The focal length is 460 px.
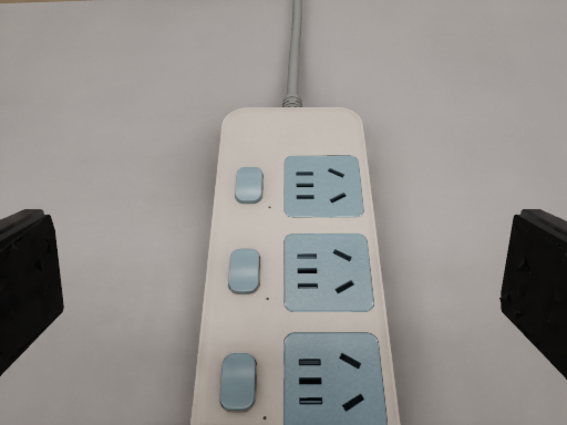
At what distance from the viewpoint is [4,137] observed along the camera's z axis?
0.842 ft

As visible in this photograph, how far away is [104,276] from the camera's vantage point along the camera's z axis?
8.25 inches

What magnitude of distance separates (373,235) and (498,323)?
6.7 centimetres

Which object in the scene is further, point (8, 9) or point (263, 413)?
point (8, 9)

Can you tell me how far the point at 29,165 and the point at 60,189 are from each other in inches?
1.05

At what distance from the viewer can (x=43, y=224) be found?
0.091 metres

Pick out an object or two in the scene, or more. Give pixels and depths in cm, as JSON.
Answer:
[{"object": "grey power cord", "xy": [294, 82], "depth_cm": 25.4}, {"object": "white power strip", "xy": [306, 352], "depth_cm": 16.1}]

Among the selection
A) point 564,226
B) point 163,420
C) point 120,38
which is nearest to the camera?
point 564,226

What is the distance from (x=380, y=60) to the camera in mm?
289

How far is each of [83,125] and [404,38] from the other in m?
0.208

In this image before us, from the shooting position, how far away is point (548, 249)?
0.082 metres

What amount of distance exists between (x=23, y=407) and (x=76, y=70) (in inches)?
7.86

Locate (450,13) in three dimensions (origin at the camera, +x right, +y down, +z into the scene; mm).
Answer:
(114, -136, 315)

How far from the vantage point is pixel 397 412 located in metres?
0.151

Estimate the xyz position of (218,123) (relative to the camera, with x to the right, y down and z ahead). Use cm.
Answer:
(-3.7, -5.1, 26.1)

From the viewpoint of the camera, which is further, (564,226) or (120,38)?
(120,38)

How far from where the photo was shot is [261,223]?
0.626ft

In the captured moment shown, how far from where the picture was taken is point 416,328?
0.195 m
